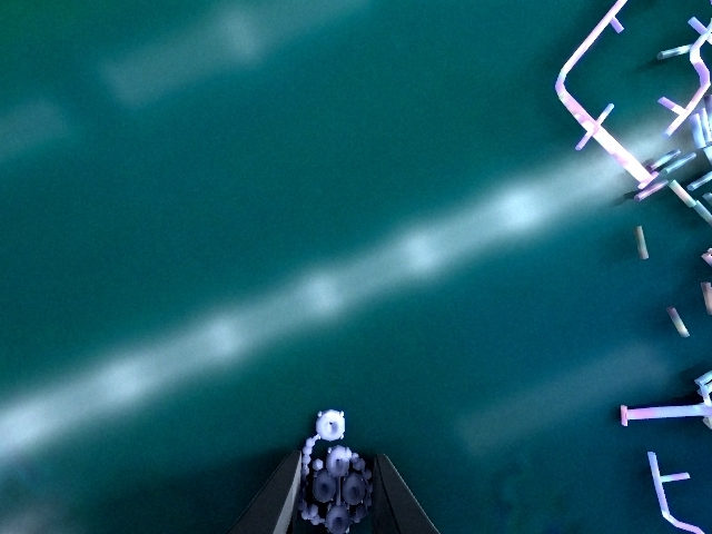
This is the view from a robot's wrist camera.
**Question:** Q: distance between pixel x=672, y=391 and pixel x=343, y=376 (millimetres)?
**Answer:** 96 millimetres

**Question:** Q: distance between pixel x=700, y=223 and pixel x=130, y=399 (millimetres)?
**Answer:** 169 millimetres

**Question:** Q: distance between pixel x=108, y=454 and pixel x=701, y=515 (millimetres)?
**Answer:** 173 millimetres

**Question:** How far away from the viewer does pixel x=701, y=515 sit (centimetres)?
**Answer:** 10.2 centimetres

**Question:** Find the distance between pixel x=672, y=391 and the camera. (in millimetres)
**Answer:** 100 millimetres

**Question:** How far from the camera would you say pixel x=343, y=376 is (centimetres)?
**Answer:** 9.8 centimetres

